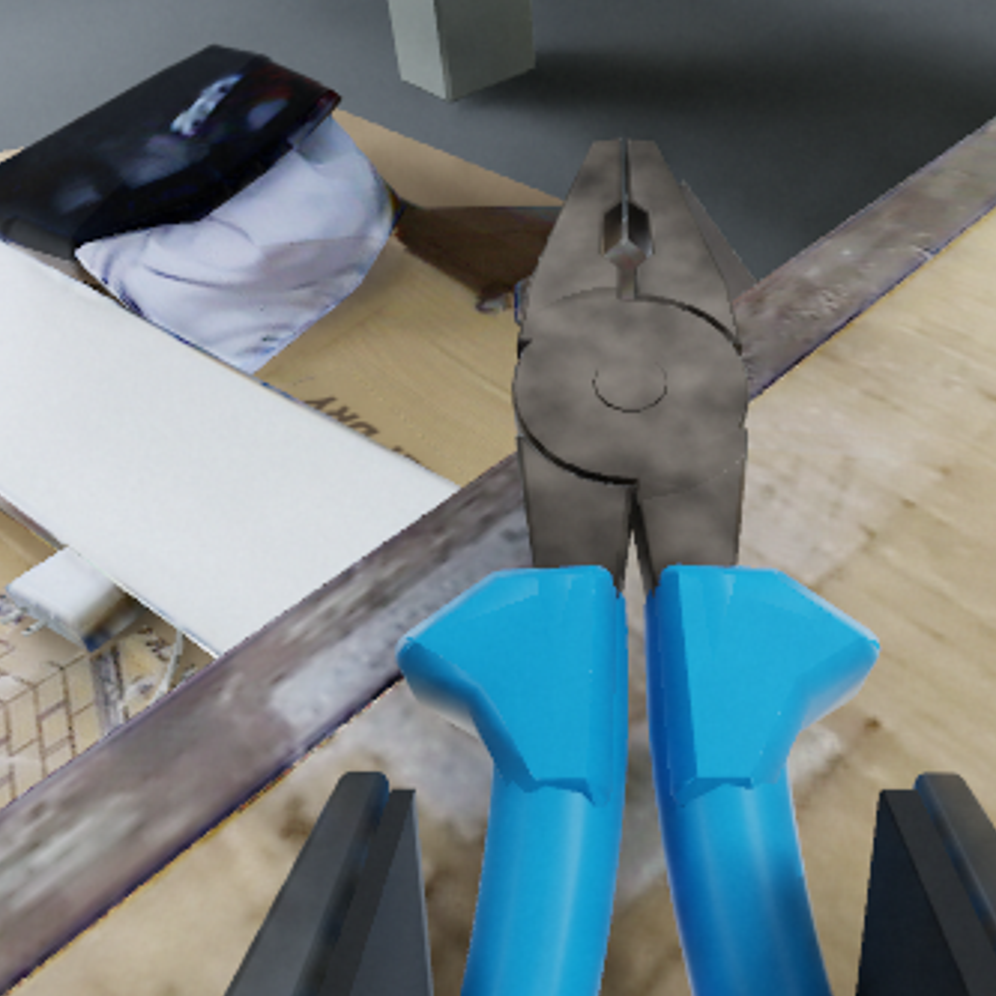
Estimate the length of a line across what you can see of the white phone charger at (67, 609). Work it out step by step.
True size ~ 5.0 cm
Edges: (21, 574), (107, 640)
Size in pixels = sqrt((107 - 21)**2 + (640 - 574)**2) = 108 px
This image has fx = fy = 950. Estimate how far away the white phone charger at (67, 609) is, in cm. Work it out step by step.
Depth = focal length * true size / size in pixels = 950 * 5.0 / 108 = 44.0 cm
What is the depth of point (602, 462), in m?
0.12
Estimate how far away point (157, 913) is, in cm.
11.6
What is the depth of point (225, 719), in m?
0.14
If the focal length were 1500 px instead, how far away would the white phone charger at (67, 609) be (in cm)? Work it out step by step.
Depth = focal length * true size / size in pixels = 1500 * 5.0 / 108 = 69.4 cm
